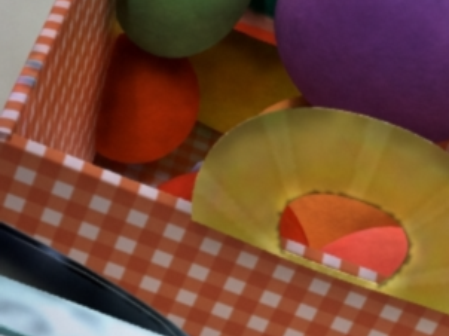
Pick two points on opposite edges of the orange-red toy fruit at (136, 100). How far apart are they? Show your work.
Real span ≈ 3.4 cm
Edge pixels: (102, 92), (197, 116)
Span in the image = √((197 - 102)² + (116 - 92)²) = 98 px
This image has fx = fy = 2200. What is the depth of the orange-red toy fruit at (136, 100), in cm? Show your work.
Distance = focal length · real span / span in the image = 2200 · 3.4 / 98 = 76.3 cm
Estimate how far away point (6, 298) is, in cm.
31.8
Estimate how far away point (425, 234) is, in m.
0.566
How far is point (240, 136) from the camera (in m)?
0.554
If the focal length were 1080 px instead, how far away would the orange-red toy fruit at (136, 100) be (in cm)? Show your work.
Distance = focal length · real span / span in the image = 1080 · 3.4 / 98 = 37.5 cm
